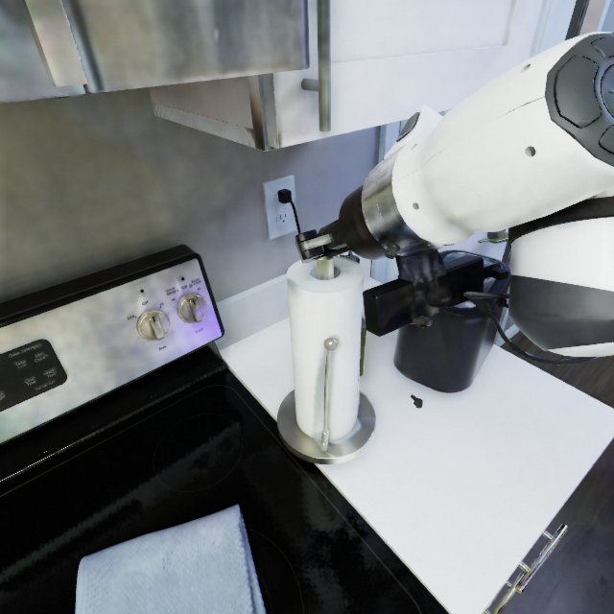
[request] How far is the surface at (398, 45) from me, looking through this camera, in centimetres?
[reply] 42.8 centimeters
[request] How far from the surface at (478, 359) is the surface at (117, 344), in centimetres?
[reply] 62.1 centimeters
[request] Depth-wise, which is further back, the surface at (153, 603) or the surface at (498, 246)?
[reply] the surface at (498, 246)
